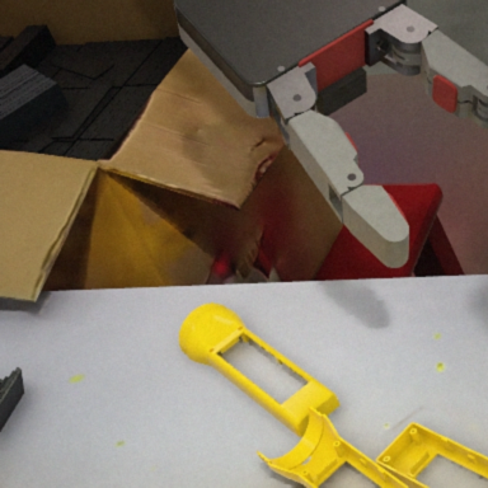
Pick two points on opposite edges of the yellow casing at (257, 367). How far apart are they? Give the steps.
Real size ~ 4.1 cm
Endpoints: (240, 389), (273, 348)
Apparent size = sqrt((273 - 240)**2 + (389 - 348)**2) = 53 px
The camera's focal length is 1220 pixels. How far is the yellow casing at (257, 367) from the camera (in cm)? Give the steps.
Distance from the camera = focal length * real size / apparent size = 1220 * 4.1 / 53 = 94.4 cm
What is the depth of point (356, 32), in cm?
87.9
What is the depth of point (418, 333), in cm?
92.9
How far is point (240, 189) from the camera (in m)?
1.141
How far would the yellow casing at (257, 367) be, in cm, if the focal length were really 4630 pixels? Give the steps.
Distance from the camera = focal length * real size / apparent size = 4630 * 4.1 / 53 = 358.2 cm
